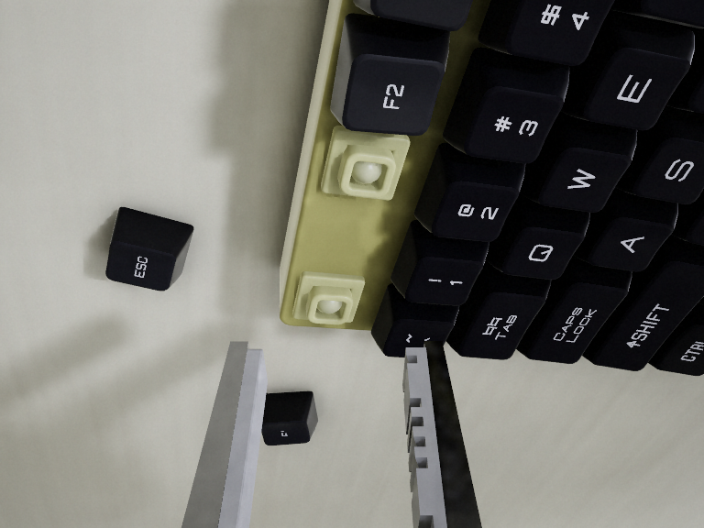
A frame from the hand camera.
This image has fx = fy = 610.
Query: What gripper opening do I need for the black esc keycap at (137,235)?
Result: My estimate is 1.9 centimeters.
